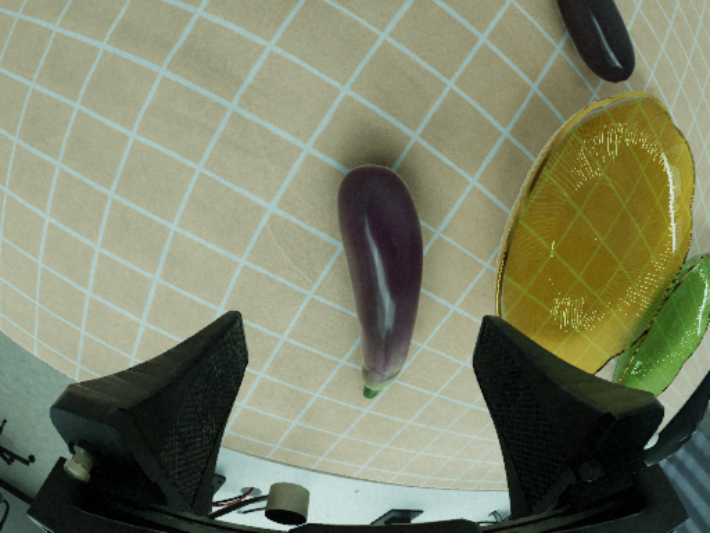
> How wide is the purple eggplant located at column 393, row 288 from the gripper's point of view? Use inches. Digits only.
1.6
> Say which is nearer to the lens: the purple eggplant located at column 393, row 288 or the amber yellow plate located at column 577, row 269.
purple eggplant
> Report the point-to-point distance between the amber yellow plate located at column 577, row 269 and the purple eggplant located at column 393, row 288. Use inches. Digits only.
7.1
